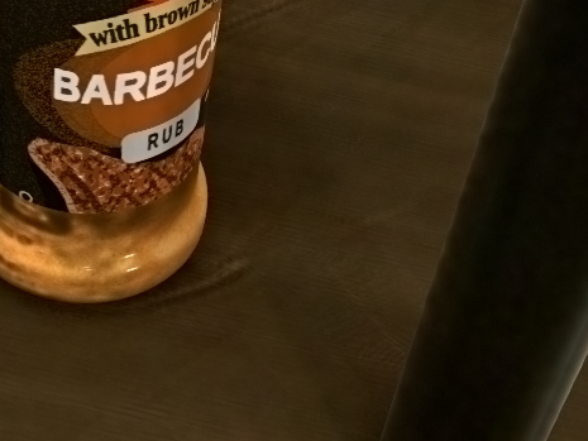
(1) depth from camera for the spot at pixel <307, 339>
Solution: approx. 0.322 m
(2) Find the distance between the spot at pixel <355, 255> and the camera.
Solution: approx. 0.340 m
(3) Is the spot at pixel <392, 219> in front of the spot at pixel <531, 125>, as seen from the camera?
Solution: no
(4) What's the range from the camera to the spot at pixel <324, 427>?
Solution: approx. 0.308 m
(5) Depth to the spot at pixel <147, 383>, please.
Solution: approx. 0.309 m
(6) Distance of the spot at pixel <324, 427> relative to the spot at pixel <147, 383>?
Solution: approx. 0.038 m
